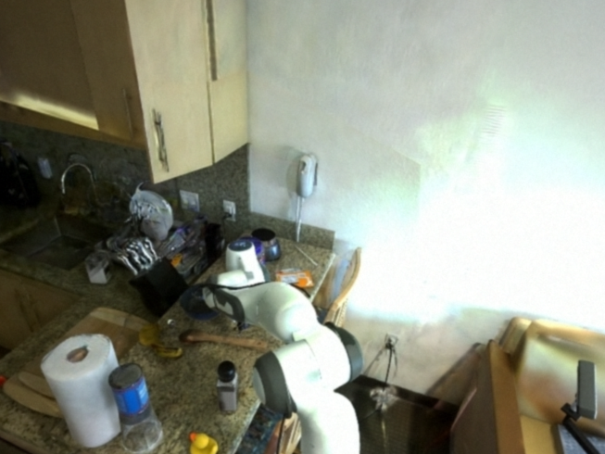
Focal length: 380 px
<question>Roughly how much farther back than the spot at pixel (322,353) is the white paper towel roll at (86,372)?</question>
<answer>Estimated 0.22 m.</answer>
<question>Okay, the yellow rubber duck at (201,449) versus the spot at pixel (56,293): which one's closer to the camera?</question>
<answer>That's the yellow rubber duck at (201,449).</answer>
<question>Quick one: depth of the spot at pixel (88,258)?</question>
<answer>1.73 m from the camera.</answer>
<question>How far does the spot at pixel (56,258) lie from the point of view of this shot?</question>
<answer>It's 2.13 m away.</answer>
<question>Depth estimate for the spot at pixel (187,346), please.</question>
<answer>The depth is 1.33 m.</answer>
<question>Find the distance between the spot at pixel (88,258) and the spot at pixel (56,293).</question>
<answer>Close to 0.28 m.</answer>
